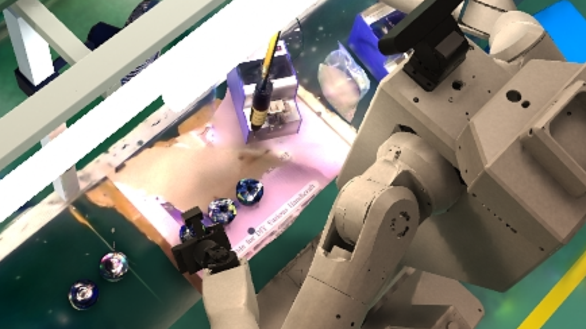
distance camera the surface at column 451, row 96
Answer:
1.41 metres
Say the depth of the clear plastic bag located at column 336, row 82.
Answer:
2.13 metres
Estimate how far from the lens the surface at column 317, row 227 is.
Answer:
2.84 metres
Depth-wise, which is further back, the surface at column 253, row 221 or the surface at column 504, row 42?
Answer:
the surface at column 253, row 221
